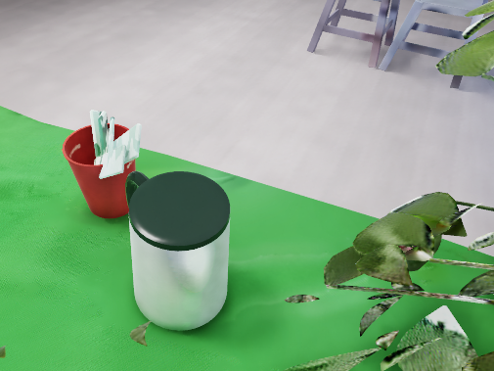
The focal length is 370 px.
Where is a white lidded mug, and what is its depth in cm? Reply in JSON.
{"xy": [180, 205], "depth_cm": 25.6}
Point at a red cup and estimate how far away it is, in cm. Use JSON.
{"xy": [101, 170], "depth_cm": 34.1}
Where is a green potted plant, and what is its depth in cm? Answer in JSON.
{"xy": [412, 242], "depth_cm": 22.4}
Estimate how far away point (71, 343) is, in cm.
29.7
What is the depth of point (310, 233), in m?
0.389
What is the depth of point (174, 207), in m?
0.254
